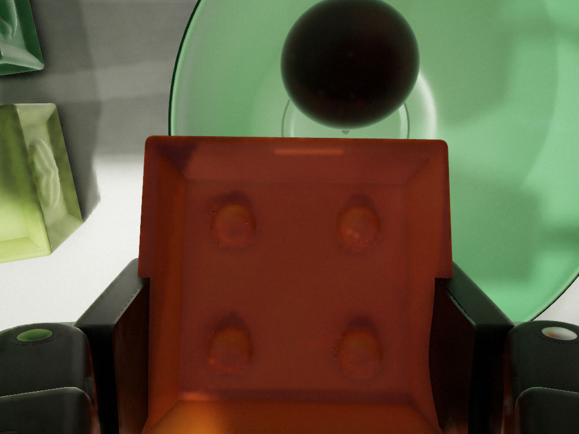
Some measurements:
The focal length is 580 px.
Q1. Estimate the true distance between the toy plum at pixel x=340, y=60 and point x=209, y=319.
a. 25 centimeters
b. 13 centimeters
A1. b. 13 centimeters

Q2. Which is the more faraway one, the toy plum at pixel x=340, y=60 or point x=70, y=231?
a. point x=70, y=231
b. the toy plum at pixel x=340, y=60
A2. a. point x=70, y=231

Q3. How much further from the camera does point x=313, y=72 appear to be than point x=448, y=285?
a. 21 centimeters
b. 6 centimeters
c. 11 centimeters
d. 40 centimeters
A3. c. 11 centimeters

